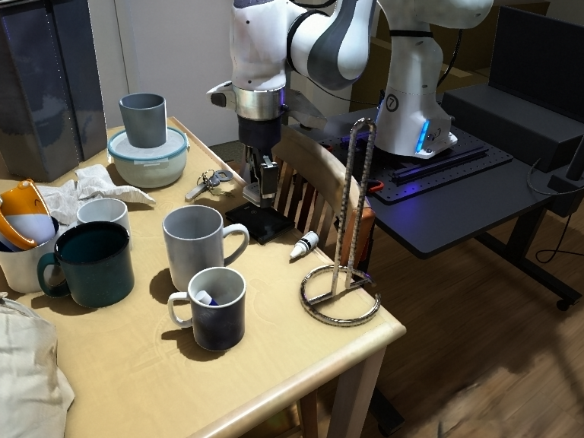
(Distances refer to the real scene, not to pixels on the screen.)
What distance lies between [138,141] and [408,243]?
0.580 m

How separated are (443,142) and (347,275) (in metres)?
0.531

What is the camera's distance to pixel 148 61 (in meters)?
2.307

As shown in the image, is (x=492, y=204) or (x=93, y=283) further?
(x=492, y=204)

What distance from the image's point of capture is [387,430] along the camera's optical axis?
127.7 centimetres

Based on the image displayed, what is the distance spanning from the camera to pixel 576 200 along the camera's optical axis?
1039 millimetres

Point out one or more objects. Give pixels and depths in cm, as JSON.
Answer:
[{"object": "dark teal cup", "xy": [106, 263], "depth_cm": 65.1}, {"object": "laptop", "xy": [531, 40], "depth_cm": 119.5}, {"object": "orange cup", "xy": [20, 206], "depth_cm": 65.7}, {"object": "large grey white mug", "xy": [188, 236], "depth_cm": 74.7}]

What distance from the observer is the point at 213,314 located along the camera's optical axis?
595 mm

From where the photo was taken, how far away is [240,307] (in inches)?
24.26

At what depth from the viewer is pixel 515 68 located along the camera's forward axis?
127.7cm

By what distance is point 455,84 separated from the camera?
2.034 metres

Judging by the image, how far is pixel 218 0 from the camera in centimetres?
234.2

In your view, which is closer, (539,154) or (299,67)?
(299,67)

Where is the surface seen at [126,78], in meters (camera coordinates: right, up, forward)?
(-0.688, 0.585, 1.900)

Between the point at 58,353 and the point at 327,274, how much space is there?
42.1 centimetres

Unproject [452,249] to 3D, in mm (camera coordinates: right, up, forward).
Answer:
(762, -143, 2108)

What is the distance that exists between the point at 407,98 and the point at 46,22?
0.721 meters

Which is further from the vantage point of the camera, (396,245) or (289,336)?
(396,245)
